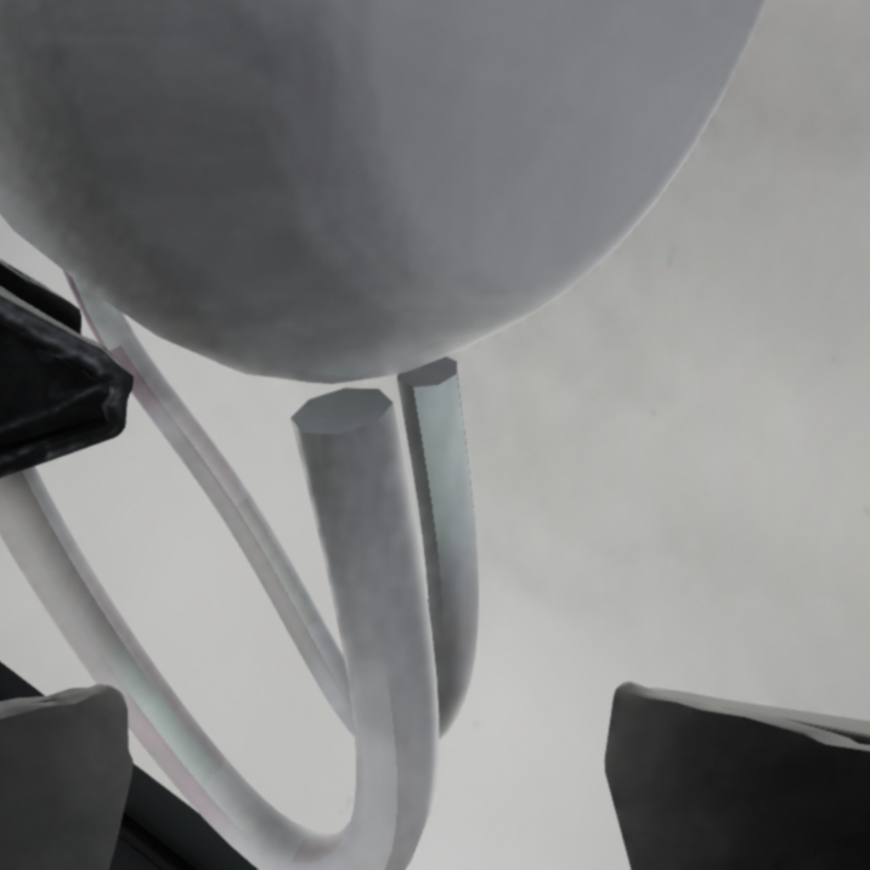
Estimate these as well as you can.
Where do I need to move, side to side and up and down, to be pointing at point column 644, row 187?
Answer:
To line the gripper up with point column 644, row 187, it should move 2.5 cm to the right and 4.8 cm up.
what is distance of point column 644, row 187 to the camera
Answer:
The camera sees point column 644, row 187 at a depth of 8.3 cm.
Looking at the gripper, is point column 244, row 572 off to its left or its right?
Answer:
The lateral correction needed for point column 244, row 572 is to the left.
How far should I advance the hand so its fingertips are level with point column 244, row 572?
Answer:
Counting only the direction the gripper points, point column 244, row 572 is ahead of the jaw tips by 22.3 cm.
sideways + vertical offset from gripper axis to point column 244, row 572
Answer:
The in-plane displacement from the gripper axis to point column 244, row 572 amounts to 5.1 cm to the left and 16.7 cm down.
